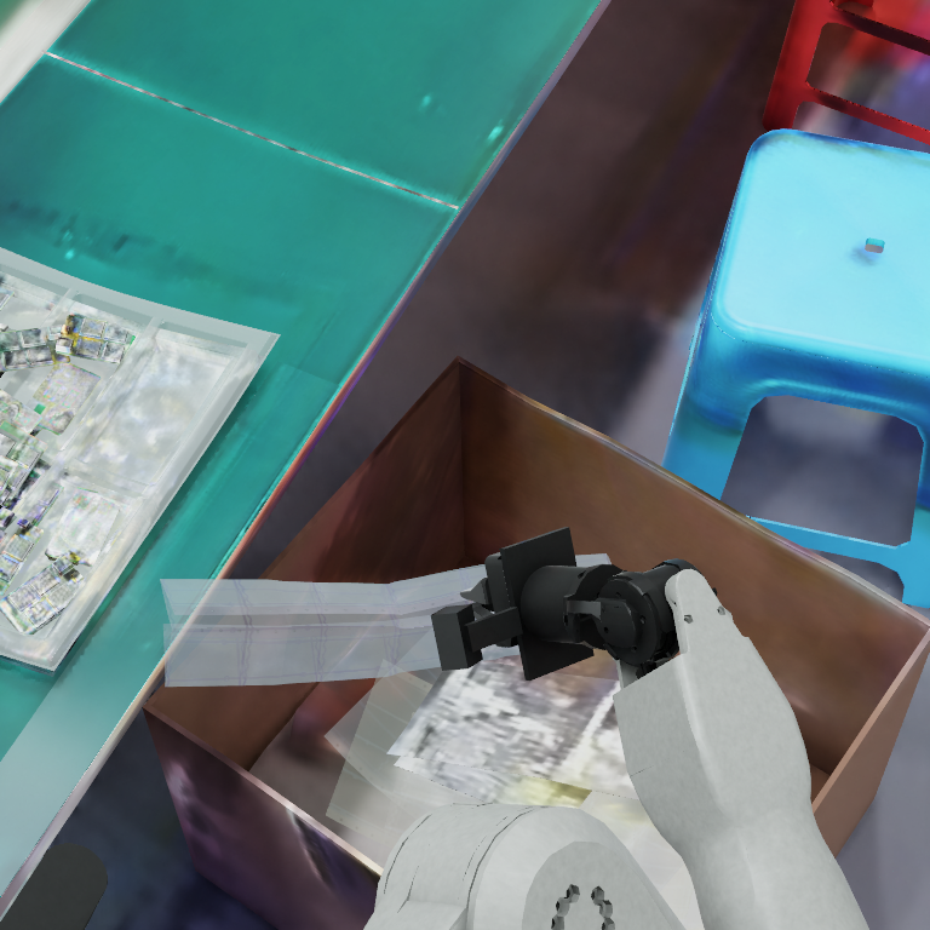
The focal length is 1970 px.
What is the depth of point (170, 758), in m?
1.890
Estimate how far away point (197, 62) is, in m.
1.856
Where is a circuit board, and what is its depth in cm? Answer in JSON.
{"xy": [23, 537], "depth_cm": 153.2}
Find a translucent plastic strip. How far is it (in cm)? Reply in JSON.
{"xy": [268, 644], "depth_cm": 151.5}
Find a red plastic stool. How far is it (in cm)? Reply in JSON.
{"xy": [786, 87], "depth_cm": 267.5}
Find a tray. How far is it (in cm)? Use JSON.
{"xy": [148, 452], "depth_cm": 158.2}
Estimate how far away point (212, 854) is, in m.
2.049
